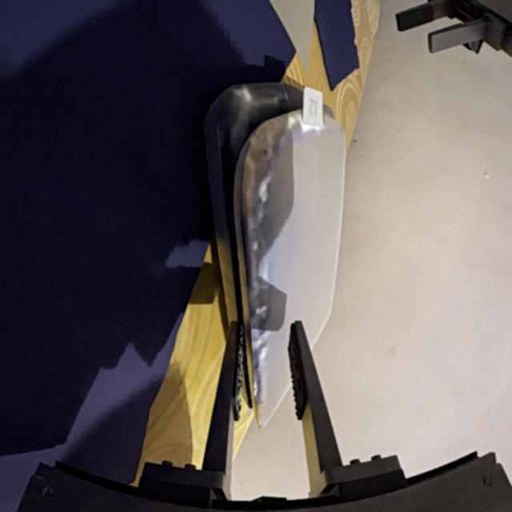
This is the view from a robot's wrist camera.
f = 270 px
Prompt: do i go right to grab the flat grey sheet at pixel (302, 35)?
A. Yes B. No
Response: A.

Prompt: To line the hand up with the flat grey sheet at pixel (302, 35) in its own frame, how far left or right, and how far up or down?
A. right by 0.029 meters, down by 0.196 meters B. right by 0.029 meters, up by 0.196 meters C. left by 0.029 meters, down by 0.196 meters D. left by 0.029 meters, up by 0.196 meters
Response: B.

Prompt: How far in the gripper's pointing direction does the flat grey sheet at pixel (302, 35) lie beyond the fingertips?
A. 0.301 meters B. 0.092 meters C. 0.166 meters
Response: B.

